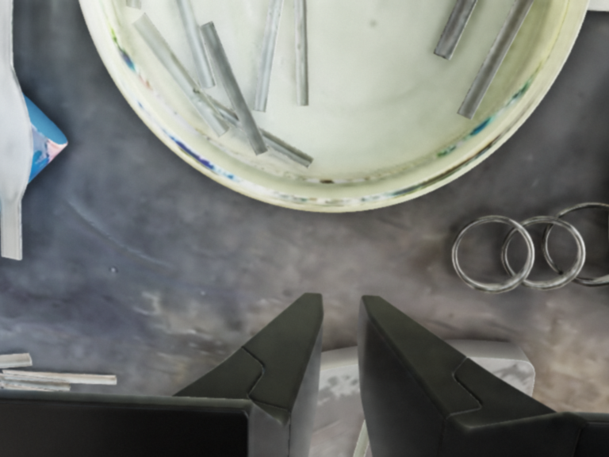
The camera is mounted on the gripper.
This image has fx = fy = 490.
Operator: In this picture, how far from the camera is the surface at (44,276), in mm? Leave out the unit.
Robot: 144
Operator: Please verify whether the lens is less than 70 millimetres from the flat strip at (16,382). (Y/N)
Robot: N
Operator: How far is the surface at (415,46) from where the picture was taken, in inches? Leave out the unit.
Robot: 4.6
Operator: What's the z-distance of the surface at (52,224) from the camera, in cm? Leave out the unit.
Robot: 13.9
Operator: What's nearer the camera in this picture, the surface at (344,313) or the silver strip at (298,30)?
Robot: silver strip at (298,30)
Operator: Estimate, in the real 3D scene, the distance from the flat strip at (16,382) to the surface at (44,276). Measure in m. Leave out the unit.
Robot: 0.038
